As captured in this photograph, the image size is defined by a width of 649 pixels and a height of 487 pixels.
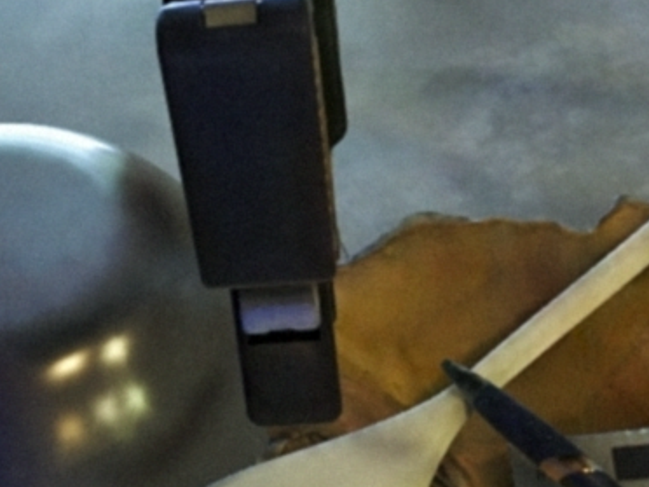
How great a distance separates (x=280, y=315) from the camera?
303 mm

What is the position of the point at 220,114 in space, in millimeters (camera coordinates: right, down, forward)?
(-18, -23, 261)

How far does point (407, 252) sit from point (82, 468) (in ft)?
0.43

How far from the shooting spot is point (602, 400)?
0.47 metres

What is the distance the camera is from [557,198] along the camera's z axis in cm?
57.5

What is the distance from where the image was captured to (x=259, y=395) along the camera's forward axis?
32.3 cm

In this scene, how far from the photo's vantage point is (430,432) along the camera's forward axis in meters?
0.42

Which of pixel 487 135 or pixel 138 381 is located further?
pixel 487 135

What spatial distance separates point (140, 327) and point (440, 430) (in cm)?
9.6

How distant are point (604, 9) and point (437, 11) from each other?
0.07 meters

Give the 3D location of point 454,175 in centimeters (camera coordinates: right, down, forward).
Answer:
(5.2, -2.7, 58.4)

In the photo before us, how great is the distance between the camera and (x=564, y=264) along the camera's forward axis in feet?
1.60

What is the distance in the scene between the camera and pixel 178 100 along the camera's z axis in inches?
10.19

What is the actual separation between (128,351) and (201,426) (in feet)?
0.12

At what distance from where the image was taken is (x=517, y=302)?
1.603 feet
